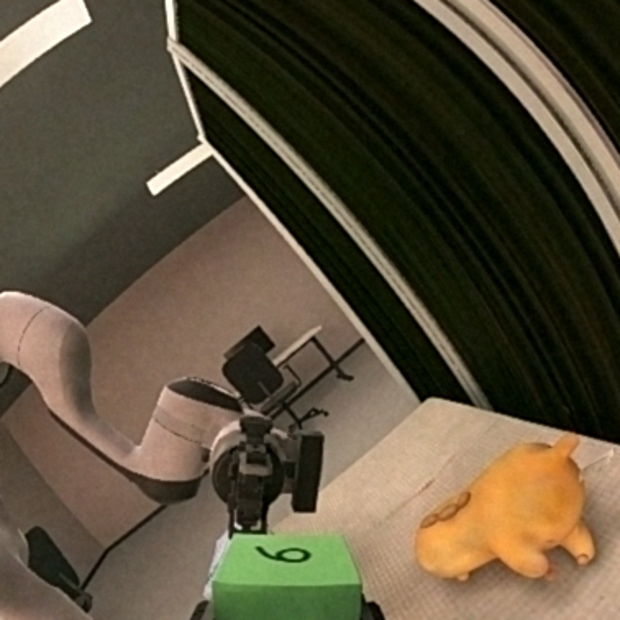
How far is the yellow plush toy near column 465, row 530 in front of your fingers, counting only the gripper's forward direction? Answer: 0.132 meters
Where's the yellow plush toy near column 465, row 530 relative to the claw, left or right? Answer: right
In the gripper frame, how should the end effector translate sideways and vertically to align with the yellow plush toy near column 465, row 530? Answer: right by 0.162 meters, then down by 0.013 meters
